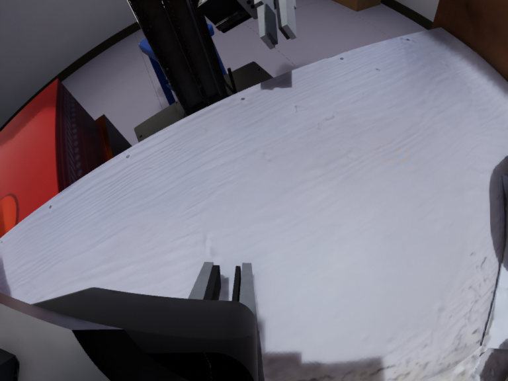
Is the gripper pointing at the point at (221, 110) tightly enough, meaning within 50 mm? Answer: No.
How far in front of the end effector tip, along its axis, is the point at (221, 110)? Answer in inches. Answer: Approximately 4.3 in.
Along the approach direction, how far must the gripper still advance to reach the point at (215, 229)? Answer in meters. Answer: Approximately 0.047 m.
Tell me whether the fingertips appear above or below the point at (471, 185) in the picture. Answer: Below.
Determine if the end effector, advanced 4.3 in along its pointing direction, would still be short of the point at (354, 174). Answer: No.
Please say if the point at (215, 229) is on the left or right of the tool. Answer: Left.
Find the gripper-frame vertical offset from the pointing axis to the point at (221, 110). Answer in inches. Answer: Up: 3.1 in.
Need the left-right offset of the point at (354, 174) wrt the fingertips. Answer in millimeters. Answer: Right: 77 mm.
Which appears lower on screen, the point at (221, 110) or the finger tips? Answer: The finger tips.
